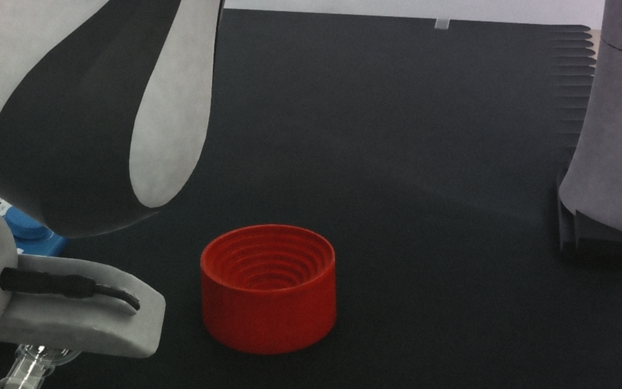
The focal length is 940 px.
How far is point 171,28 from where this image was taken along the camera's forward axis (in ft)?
1.17

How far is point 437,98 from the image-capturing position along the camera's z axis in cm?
108.0

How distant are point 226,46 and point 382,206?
0.50 metres

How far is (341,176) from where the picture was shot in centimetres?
89.6

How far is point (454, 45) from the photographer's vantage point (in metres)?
1.26

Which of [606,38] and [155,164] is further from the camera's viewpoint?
[606,38]

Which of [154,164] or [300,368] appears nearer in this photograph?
[154,164]

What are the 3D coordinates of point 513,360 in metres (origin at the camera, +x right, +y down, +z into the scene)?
(0.137, 0.112, 0.637)

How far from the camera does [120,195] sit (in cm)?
35.8

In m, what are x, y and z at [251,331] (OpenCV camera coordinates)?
(-0.040, 0.092, 0.636)

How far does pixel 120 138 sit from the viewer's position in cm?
34.5

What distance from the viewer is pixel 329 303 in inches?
25.95

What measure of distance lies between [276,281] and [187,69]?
34.5 centimetres

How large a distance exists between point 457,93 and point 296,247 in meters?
0.47

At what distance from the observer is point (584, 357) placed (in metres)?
0.64

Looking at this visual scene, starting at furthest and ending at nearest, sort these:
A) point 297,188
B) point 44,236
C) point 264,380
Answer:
point 297,188, point 44,236, point 264,380

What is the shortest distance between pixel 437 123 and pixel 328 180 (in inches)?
7.27
